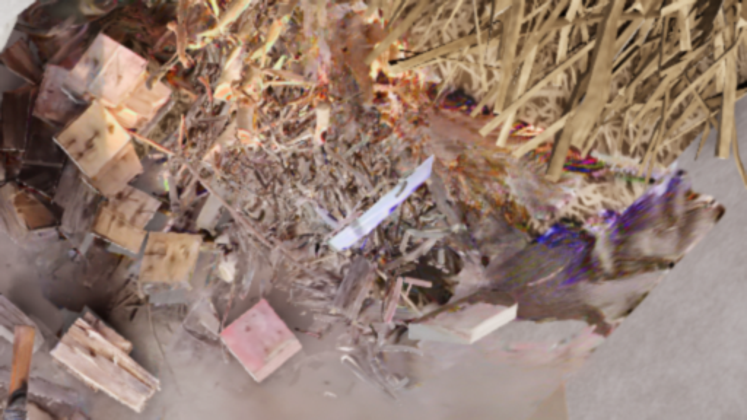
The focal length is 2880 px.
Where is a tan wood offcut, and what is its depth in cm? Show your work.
Location: (102, 137)
Edges: (71, 158), (113, 116)
Size in pixels = √((113 − 71)² + (158 − 116)²) = 59 px
True size ≈ 9.1 cm
Depth = focal length × true size / size in pixels = 2880 × 9.1 / 59 = 444.2 cm
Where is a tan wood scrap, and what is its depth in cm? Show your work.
Location: (177, 263)
Edges: (161, 293), (176, 233)
Size in pixels = √((176 − 161)² + (293 − 233)²) = 62 px
True size ≈ 10.0 cm
Depth = focal length × true size / size in pixels = 2880 × 10.0 / 62 = 464.5 cm
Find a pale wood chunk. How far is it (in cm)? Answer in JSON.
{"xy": [127, 381], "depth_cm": 440.0}
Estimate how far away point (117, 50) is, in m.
4.406
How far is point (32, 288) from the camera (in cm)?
450.7
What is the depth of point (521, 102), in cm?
436.9
